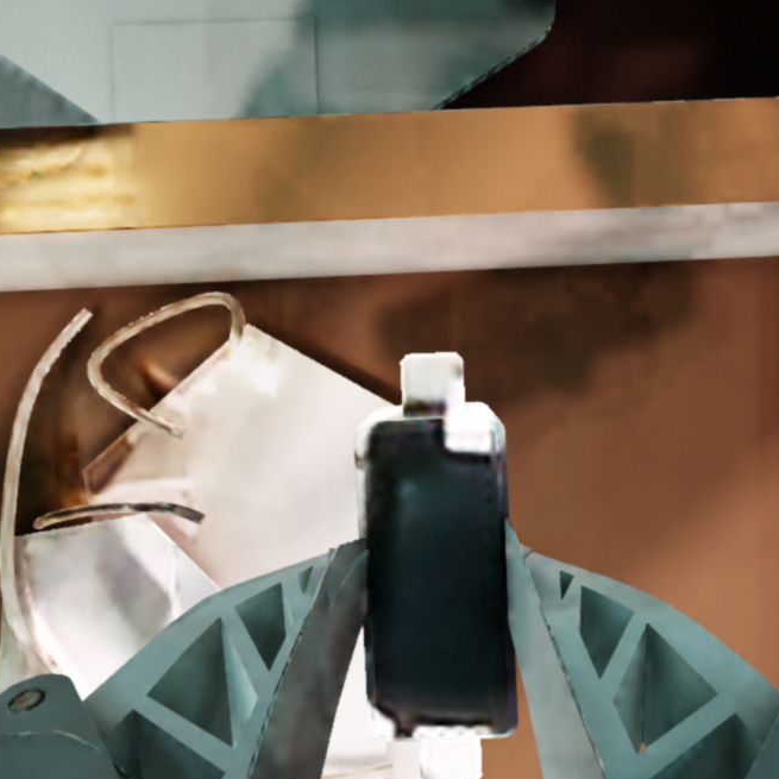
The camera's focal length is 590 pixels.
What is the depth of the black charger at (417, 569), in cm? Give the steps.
Physical size ≈ 2.6 cm
Opposite edges: (366, 572), (506, 565)
Size in pixels = √((506 - 366)² + (572 - 565)²) = 140 px
Distance = focal length · physical size / size in pixels = 590 · 2.6 / 140 = 11.0 cm
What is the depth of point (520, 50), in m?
0.741
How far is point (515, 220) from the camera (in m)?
0.128
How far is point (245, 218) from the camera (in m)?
0.119
